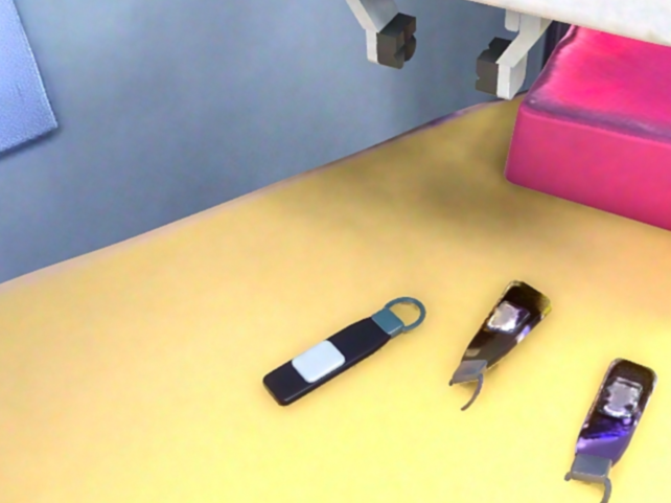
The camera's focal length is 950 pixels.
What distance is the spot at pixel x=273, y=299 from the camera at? 489 mm, roughly.
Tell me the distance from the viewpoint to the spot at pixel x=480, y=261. That's 499 mm.
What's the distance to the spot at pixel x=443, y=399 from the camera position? 439 mm.
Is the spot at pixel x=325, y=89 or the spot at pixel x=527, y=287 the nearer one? The spot at pixel x=527, y=287 is closest.
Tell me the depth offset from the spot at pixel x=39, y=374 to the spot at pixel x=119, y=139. Estimated 439 mm.
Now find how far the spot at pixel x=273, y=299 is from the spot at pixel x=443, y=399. They're about 105 mm apart.
